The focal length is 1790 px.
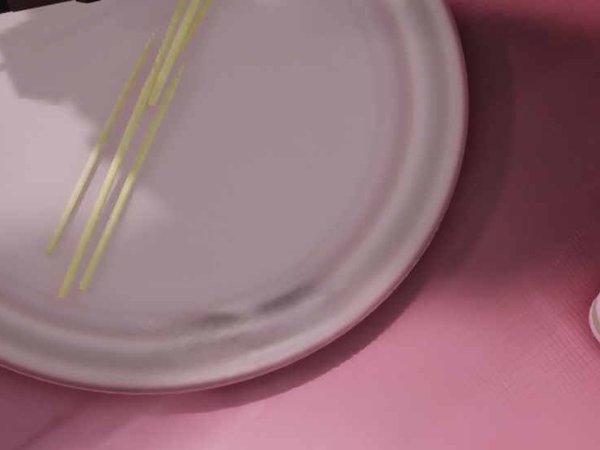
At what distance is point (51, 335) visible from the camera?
401mm

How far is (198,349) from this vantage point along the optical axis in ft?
1.321

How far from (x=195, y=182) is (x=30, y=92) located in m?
0.046

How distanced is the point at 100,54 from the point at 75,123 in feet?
0.065

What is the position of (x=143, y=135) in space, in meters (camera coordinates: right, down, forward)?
(-0.038, -0.022, 0.429)

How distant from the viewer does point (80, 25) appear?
1.441ft

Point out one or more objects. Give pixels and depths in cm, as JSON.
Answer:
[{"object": "toothpick", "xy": [74, 197], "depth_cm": 41.8}]

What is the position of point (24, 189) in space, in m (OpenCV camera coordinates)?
(-0.065, -0.008, 0.421)

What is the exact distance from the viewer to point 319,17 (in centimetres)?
44.7

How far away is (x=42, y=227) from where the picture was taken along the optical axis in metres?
0.417

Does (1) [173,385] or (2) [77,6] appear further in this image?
(2) [77,6]

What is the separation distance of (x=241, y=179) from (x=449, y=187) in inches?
1.95

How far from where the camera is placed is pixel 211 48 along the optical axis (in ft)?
1.444

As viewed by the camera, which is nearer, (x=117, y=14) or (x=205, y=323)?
(x=205, y=323)

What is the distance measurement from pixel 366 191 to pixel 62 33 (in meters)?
0.084

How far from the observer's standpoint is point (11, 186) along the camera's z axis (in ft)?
1.380

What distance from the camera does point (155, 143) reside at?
16.87 inches
